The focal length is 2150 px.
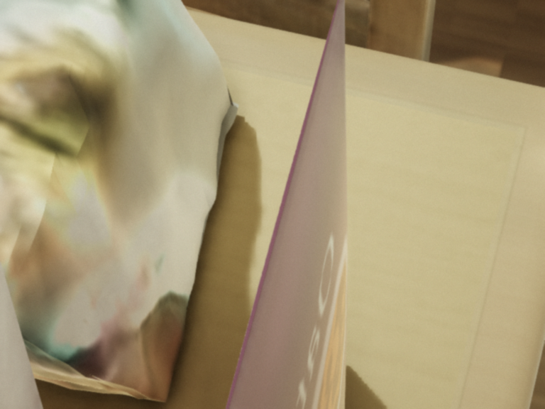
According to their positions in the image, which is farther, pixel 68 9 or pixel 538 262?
pixel 538 262

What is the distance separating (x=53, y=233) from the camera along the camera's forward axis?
75.3cm

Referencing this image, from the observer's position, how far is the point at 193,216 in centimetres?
86.0

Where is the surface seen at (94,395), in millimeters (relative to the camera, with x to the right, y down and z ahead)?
(-70, 75, 846)

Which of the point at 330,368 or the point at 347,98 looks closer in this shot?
the point at 330,368

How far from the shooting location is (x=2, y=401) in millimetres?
584

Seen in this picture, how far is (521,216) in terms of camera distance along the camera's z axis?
88.0 centimetres

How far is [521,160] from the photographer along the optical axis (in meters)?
0.892

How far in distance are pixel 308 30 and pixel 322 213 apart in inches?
23.75

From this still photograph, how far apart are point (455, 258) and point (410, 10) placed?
0.309m

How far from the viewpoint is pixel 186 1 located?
1.254 m

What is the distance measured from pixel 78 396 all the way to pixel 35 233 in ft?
0.398

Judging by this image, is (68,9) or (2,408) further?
(68,9)

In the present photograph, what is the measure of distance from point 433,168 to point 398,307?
2.56 inches

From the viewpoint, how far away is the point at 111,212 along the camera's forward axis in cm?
78.8

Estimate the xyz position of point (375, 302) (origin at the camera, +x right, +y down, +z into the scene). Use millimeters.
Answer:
(41, 39, 863)

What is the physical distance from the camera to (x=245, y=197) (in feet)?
2.905

